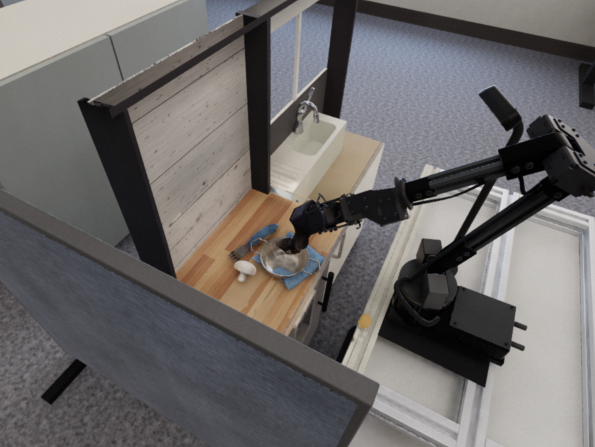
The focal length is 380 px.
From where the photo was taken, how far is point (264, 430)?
610mm

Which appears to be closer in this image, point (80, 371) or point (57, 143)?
point (57, 143)

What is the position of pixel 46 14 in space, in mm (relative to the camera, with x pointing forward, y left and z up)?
(1133, 760, 630)

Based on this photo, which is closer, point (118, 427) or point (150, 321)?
point (150, 321)

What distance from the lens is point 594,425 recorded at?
62.5cm

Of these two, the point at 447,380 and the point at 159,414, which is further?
the point at 159,414

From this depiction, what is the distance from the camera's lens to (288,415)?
496 mm

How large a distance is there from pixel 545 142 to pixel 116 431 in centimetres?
117.9

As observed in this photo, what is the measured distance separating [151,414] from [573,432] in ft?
3.22

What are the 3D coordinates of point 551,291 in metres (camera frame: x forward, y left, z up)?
(0.832, -0.541, -0.146)

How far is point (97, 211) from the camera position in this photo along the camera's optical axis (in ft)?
4.14

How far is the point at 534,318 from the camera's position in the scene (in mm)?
785

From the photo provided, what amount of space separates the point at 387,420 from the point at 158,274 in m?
0.44

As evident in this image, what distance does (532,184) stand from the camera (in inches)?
72.41

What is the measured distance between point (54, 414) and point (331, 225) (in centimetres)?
101.9

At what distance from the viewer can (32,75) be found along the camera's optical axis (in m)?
0.91

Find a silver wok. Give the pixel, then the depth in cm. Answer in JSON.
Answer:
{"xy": [287, 262], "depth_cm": 78.8}

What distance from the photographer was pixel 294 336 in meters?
0.86

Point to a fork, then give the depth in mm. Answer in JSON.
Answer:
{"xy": [269, 229], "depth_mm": 834}
